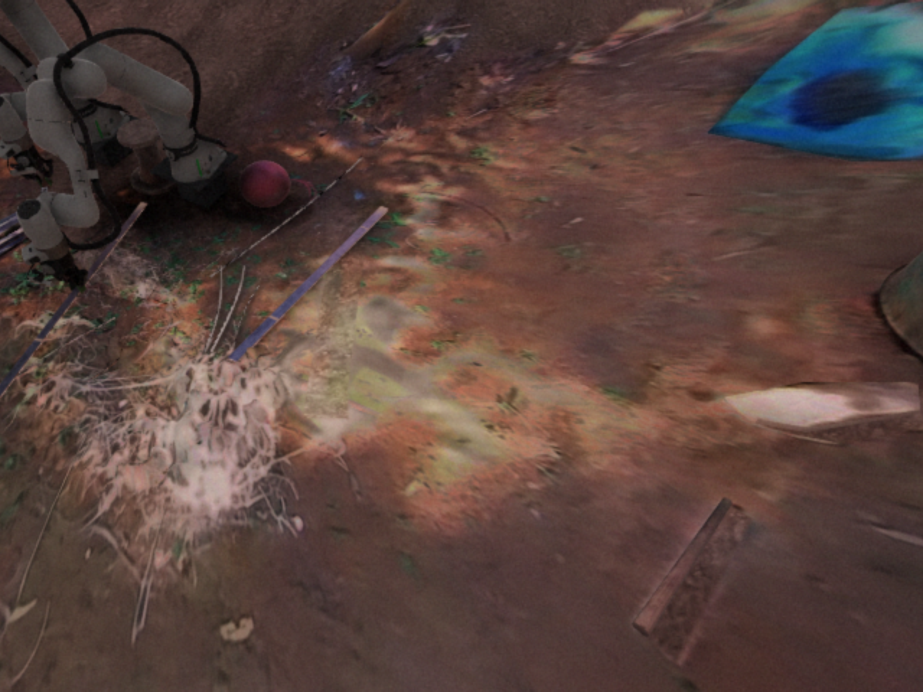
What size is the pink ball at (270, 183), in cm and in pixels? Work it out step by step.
Actual size ≈ 18.6 cm
Opposite edges: (239, 183), (289, 183)
Apparent size = 289 - 239 = 50 px
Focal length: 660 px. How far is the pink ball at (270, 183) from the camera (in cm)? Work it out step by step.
Depth = focal length * actual size / apparent size = 660 * 18.6 / 50 = 245.5 cm
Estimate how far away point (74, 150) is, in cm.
196.6
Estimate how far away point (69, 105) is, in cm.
191.6
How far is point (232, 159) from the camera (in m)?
2.581
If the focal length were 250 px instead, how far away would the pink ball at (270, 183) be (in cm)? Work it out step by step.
Depth = focal length * actual size / apparent size = 250 * 18.6 / 50 = 93.0 cm
